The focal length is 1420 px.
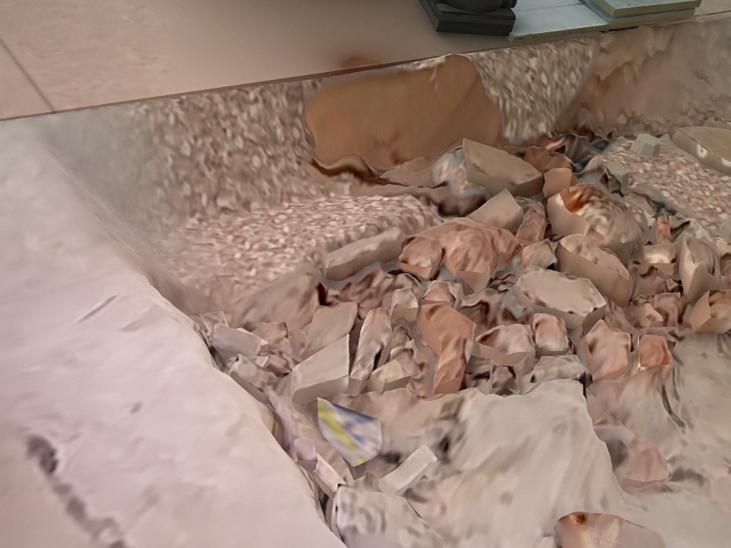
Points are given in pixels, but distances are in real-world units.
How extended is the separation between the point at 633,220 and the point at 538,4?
9.81 inches

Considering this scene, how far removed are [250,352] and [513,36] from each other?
39.2 cm

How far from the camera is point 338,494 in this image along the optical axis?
726 mm

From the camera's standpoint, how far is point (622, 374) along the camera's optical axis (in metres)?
0.871

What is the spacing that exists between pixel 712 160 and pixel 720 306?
0.211m

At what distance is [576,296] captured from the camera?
35.62 inches

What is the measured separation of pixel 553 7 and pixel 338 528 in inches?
22.72

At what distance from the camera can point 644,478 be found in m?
0.818

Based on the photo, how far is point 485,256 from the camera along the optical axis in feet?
3.009

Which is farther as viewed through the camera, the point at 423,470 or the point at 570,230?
the point at 570,230

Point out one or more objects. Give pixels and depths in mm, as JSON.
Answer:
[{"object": "white yellow blue fragment", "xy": [360, 439], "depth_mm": 787}]

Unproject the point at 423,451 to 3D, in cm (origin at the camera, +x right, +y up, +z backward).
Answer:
(3.2, -9.8, -78.7)

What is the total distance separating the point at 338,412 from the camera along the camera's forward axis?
80.0cm

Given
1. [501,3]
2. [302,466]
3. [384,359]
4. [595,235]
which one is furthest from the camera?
[501,3]

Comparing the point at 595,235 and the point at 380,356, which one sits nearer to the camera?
the point at 380,356

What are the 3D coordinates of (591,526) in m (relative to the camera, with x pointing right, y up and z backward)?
(0.116, -0.130, -0.730)

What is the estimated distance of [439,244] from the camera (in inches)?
36.39

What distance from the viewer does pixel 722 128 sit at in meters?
1.146
